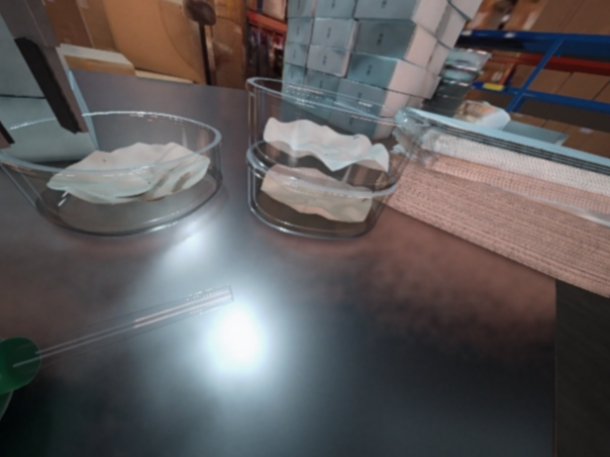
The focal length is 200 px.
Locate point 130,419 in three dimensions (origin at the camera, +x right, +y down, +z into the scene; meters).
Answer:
(-0.080, 0.087, 0.089)

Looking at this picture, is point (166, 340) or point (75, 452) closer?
point (75, 452)

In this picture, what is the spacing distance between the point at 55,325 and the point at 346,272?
191mm

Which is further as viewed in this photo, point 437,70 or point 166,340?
point 437,70

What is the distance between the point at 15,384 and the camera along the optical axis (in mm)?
75

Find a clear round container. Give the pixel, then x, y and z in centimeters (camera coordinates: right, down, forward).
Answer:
[350, 155], at (3.3, -5.4, 15.0)

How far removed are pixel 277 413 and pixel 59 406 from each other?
0.10 m

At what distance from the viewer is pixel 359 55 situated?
23.31 inches

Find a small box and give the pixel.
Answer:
[387,69]

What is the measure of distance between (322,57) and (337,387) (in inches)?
33.73

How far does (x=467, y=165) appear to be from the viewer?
226mm

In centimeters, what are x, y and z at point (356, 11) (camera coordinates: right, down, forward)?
(13.7, -58.2, 54.5)

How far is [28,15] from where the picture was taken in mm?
105

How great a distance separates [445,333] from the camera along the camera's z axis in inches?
5.97

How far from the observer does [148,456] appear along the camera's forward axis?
82 mm

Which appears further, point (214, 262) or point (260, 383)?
point (214, 262)

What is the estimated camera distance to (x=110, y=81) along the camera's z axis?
0.56 meters

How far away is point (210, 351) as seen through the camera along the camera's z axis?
11.5 centimetres

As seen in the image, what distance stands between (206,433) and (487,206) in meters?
0.33
